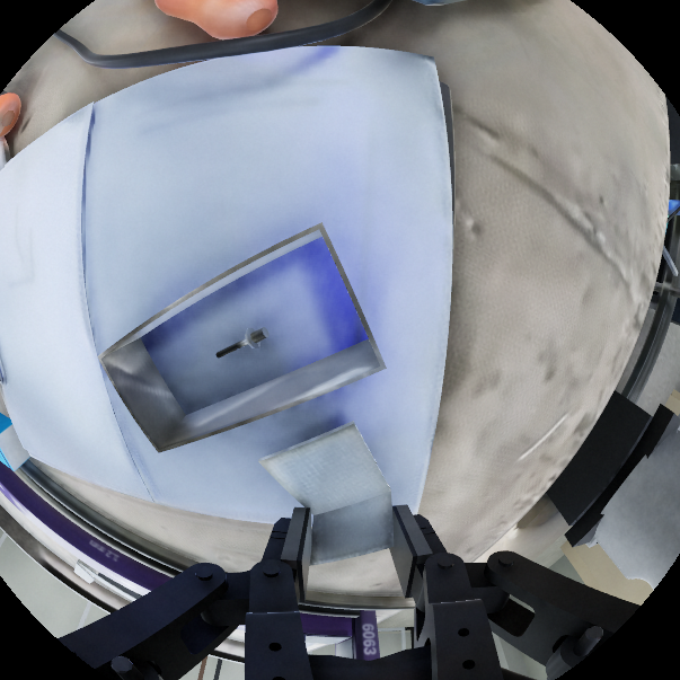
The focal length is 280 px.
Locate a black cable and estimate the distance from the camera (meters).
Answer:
(310,37), 0.051 meters

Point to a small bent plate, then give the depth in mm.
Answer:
(345, 530), 100 mm

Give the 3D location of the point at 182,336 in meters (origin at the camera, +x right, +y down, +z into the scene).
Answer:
(-0.060, -0.001, 0.095)

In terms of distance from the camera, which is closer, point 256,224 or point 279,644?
point 279,644

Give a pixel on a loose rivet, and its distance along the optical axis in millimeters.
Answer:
[254,336], 90 millimeters

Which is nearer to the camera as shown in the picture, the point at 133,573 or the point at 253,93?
the point at 253,93

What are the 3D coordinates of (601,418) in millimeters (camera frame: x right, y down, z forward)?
(280, 86, 203)

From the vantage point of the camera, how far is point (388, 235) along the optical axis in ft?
0.29

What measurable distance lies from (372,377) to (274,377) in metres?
0.04

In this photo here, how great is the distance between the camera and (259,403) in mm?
85

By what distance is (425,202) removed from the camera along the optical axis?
0.276 ft

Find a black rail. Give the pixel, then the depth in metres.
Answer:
(89, 518), 0.143 metres

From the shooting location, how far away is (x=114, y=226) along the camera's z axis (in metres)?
0.08

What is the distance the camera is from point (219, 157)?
77 millimetres

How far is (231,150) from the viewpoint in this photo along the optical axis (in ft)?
0.25

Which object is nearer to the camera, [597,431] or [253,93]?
[253,93]

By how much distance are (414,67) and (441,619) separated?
16.4 centimetres

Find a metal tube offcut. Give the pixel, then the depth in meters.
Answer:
(334, 371), 0.083 meters

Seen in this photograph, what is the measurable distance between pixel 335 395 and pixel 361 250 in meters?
0.05

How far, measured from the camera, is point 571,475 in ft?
0.70

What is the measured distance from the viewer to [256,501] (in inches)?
4.74

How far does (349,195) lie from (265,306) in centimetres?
4.6
